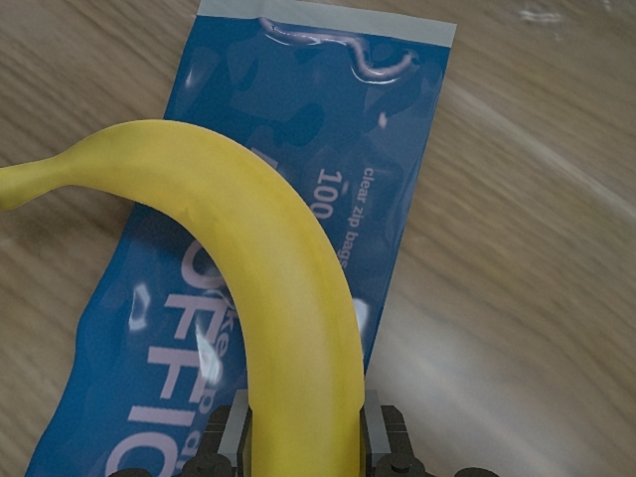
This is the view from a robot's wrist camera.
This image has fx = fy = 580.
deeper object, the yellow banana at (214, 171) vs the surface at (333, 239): The surface at (333, 239)
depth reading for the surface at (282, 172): 9.3 inches
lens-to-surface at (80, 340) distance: 8.6 inches
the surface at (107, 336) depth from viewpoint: 8.5 inches
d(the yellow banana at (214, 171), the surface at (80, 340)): 3.6 inches
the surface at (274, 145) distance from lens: 9.4 inches
